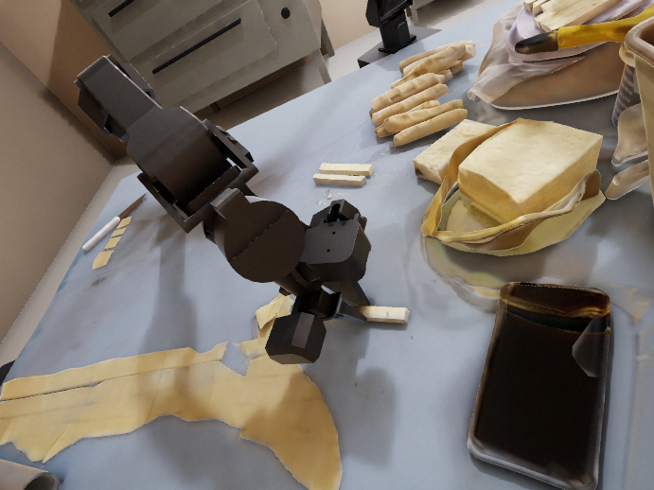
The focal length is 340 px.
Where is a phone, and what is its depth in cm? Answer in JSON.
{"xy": [556, 446], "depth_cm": 25.9}
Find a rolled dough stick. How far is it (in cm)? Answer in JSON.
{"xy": [408, 102], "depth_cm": 56.5}
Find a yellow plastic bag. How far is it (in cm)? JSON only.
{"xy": [449, 223], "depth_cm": 43.2}
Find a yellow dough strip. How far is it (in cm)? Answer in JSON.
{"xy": [52, 380], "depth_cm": 61.1}
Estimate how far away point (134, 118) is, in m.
0.310
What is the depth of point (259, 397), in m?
0.406
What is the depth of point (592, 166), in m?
0.370
